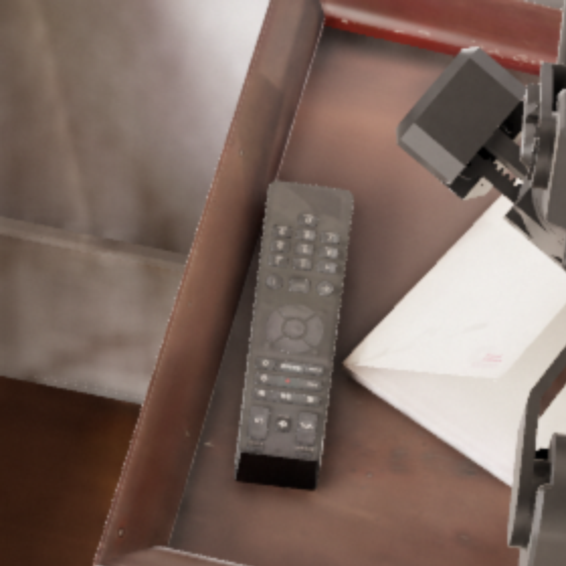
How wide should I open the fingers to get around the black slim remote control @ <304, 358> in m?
0.05
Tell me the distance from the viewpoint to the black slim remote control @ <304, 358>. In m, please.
1.66
